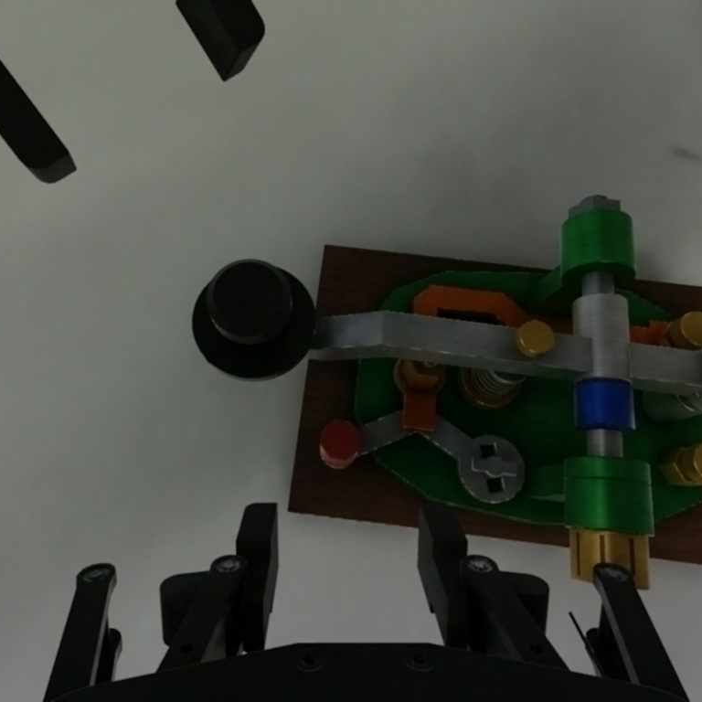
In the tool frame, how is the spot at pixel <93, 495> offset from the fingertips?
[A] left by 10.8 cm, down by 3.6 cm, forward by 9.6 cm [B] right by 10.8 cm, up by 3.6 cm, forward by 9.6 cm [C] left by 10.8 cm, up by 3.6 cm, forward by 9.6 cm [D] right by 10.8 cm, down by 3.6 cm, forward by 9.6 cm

[A]

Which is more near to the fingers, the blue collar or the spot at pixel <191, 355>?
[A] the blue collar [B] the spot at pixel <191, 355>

[A]

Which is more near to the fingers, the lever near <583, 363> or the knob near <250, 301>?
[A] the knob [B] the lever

[A]

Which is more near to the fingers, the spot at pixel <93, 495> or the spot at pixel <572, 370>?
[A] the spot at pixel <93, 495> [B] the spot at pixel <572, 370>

[B]

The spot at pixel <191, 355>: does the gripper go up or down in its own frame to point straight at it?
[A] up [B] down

[A]

